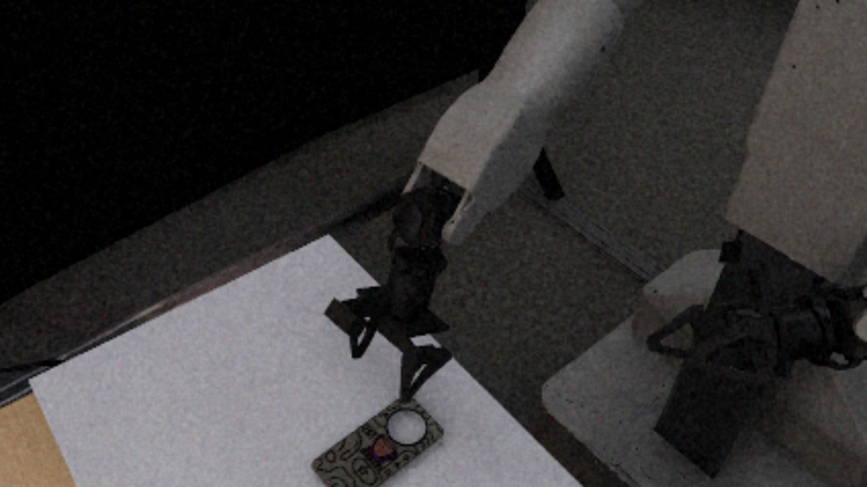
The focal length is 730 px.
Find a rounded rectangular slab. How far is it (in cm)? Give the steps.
Position in the image: (360, 457)
Edges: (359, 427), (397, 476)
Apparent size = √((397 − 359)² + (476 − 427)²) = 62 px
Real size ≈ 7.9 cm
Depth = focal length × real size ÷ apparent size = 730 × 7.9 ÷ 62 = 93.0 cm
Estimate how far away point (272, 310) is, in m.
1.11
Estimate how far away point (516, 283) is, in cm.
193.5
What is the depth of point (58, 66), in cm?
167.8
